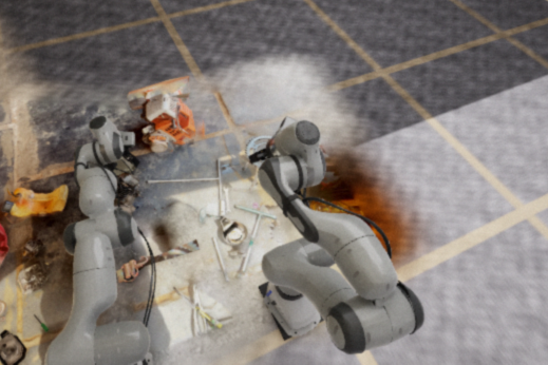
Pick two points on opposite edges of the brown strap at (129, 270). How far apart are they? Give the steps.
True size ≈ 13.2 cm
Edges: (118, 281), (145, 256)
Size in the image = √((145 − 118)² + (281 − 256)²) = 37 px
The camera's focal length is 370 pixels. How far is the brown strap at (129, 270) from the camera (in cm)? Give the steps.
Depth = focal length × true size ÷ size in the image = 370 × 13.2 ÷ 37 = 132.0 cm
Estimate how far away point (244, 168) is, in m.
1.707
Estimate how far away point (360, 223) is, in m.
0.842
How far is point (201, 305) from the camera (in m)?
1.351
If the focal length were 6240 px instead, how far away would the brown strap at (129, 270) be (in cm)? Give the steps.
Depth = focal length × true size ÷ size in the image = 6240 × 13.2 ÷ 37 = 2226.2 cm
